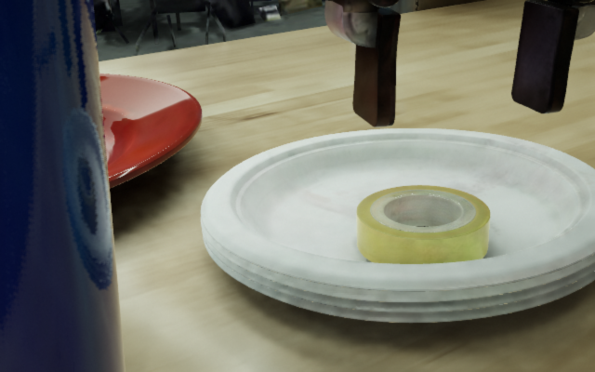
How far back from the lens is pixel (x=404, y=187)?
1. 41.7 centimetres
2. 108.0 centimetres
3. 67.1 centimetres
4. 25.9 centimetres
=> 4.
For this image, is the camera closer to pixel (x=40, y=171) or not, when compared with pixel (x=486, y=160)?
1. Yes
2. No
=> 1.
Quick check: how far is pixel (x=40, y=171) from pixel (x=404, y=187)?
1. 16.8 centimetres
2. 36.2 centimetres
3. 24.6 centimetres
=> 1.
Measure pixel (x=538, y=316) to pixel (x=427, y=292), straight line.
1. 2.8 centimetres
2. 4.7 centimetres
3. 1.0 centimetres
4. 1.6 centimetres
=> 2.
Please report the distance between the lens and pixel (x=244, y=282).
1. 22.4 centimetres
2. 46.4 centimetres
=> 1.
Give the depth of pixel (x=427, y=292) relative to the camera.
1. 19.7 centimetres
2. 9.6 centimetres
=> 1.
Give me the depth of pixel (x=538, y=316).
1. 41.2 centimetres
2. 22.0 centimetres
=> 2.
